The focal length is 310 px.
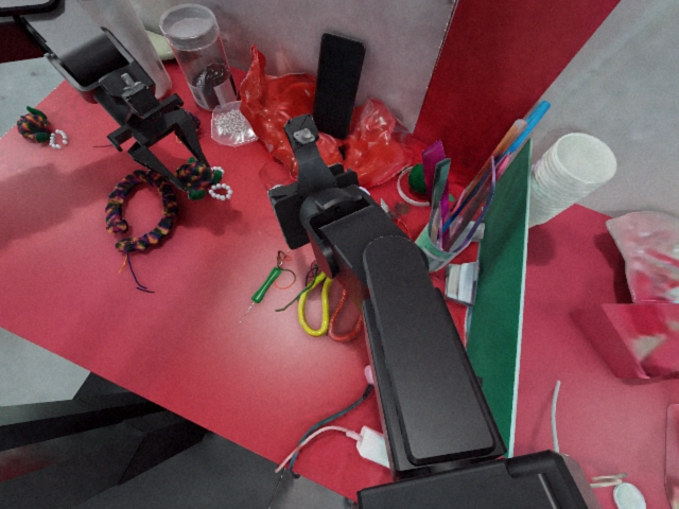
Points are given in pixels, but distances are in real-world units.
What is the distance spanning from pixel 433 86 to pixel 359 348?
432 millimetres

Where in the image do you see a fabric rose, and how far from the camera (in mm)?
(196, 170), 433 mm

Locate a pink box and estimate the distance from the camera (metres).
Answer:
(650, 338), 0.429 metres

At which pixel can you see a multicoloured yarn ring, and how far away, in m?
[115, 223], 0.496 m

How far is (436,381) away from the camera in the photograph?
165 mm

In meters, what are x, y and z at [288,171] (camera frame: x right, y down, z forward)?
(-0.097, -0.157, 0.575)

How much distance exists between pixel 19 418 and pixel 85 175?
39.1cm

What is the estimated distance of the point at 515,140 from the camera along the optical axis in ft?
1.223

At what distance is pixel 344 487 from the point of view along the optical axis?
399mm

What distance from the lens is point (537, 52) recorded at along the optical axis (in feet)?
1.193

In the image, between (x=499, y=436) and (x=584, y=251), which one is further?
(x=584, y=251)

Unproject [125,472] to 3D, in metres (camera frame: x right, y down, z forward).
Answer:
(-0.343, 0.350, 0.490)

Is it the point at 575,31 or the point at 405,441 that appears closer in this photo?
the point at 405,441

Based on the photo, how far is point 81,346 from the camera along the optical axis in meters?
0.447

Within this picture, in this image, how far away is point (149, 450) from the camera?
538 millimetres

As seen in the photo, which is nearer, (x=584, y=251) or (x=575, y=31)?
(x=575, y=31)

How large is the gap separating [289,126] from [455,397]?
252 mm

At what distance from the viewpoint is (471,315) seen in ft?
1.597

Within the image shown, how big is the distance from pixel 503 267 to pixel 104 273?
60.2cm

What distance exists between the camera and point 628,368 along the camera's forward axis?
0.438 meters
